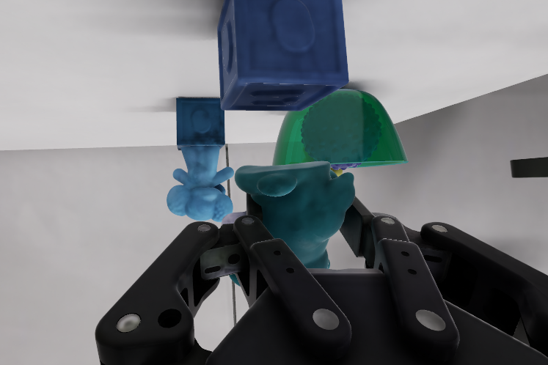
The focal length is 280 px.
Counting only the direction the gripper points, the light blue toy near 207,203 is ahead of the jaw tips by 14cm.
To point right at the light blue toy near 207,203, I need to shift 7cm to the left and 7cm down.
